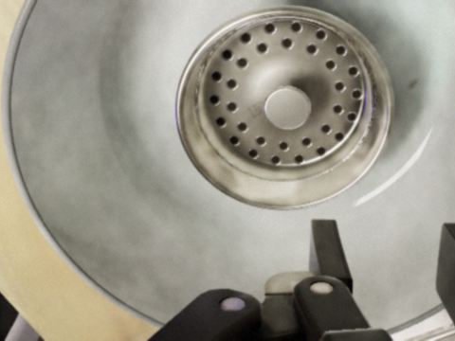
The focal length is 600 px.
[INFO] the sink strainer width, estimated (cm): 8.1
